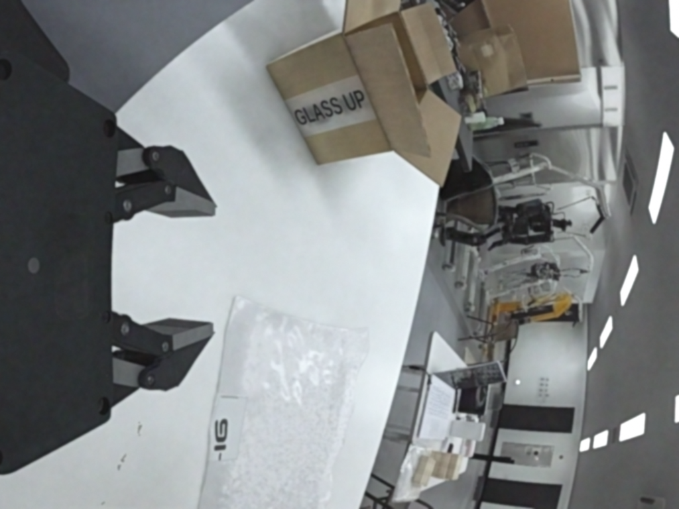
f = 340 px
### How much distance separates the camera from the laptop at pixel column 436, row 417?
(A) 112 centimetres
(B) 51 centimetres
A

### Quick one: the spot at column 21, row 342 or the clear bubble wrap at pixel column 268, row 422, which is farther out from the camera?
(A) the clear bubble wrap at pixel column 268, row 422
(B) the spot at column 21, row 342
A

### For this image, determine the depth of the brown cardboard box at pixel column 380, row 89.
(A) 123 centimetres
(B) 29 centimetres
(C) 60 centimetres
B

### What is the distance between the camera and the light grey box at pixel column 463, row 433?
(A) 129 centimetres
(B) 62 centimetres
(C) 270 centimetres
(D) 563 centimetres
A

